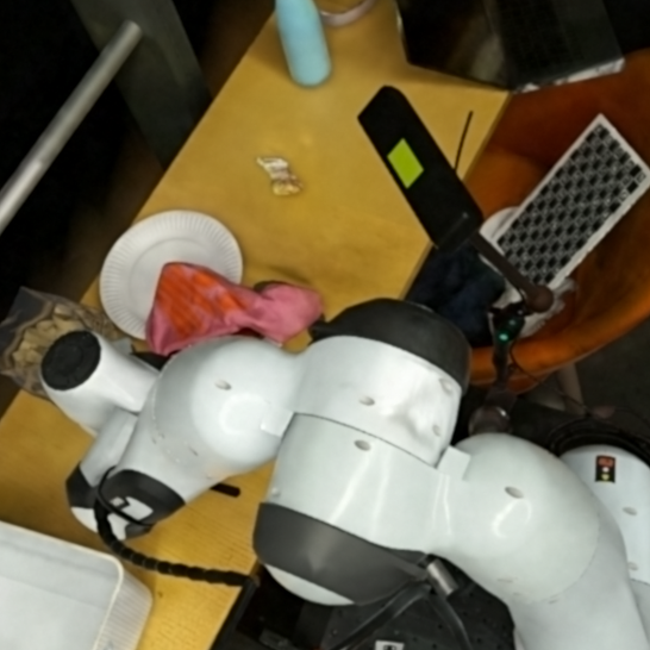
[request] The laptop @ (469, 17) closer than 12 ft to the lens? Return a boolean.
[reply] True
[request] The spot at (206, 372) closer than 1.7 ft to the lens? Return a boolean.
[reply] False
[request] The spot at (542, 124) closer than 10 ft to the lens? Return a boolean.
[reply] True
